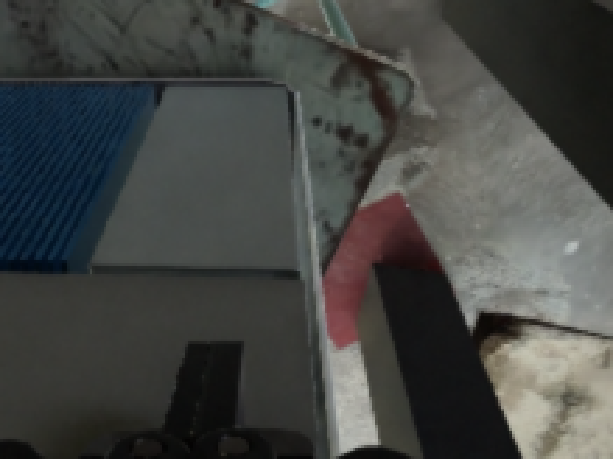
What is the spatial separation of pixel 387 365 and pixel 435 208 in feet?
0.975

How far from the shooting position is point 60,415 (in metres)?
0.177

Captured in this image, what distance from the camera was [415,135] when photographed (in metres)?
1.307

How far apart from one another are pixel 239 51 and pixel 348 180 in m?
0.096

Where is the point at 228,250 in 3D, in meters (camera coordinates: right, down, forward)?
(-0.024, 0.006, 0.246)

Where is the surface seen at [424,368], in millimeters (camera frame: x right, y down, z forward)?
(162, 192, 1165)

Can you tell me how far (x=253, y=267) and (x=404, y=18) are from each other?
1.046 meters

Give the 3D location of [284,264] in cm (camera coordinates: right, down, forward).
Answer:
(-0.7, 1.0, 23.9)

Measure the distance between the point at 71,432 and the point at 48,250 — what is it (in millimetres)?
84

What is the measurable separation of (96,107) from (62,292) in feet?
0.552

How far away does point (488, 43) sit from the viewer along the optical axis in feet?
3.215

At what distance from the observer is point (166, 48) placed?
42.0cm

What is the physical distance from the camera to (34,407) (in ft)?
0.587

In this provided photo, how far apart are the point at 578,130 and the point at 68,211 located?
0.559 m

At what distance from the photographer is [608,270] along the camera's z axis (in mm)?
1453

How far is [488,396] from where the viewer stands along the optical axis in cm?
114.0

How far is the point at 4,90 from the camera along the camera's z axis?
1.300 ft

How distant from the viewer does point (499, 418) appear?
3.617ft
